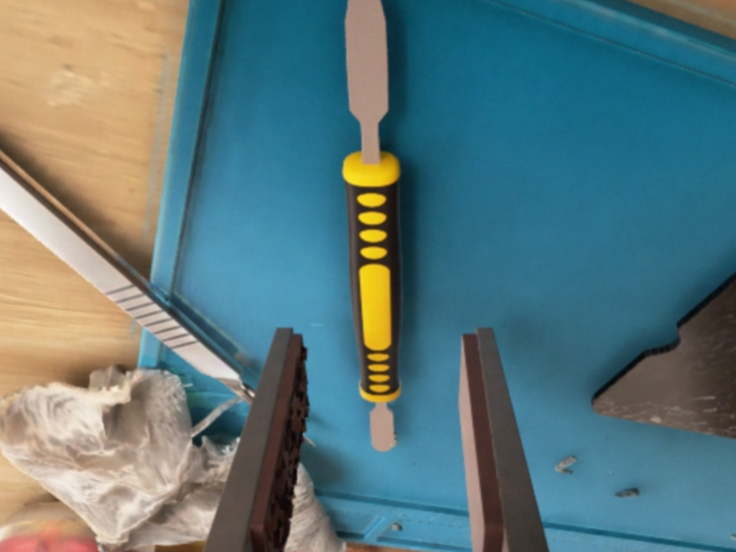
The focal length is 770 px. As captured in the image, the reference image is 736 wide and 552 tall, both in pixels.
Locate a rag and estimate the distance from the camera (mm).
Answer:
(108, 439), 203 mm

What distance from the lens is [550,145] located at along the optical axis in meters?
0.140

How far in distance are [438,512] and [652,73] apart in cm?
19.2

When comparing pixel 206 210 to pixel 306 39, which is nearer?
pixel 306 39

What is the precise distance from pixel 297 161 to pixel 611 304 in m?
0.082

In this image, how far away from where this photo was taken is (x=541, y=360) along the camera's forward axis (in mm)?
197

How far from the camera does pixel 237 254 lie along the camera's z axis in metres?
0.167

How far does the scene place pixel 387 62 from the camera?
0.122 meters

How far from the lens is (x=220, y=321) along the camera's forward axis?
0.616 ft

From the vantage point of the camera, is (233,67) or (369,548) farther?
(369,548)

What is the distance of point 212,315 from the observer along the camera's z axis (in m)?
0.186

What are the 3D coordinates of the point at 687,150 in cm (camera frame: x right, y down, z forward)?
(5.9, -2.3, 14.0)

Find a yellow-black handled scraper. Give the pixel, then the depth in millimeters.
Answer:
[372, 265], 156 millimeters

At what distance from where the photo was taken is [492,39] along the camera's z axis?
12.4cm

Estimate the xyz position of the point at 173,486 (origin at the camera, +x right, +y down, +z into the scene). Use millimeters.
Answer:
(-53, 57, 209)

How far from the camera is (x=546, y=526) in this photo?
0.287 metres

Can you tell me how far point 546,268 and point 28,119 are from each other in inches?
4.19

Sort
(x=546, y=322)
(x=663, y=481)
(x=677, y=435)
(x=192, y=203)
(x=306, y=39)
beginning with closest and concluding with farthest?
(x=306, y=39)
(x=192, y=203)
(x=546, y=322)
(x=677, y=435)
(x=663, y=481)

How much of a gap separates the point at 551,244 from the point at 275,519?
80mm
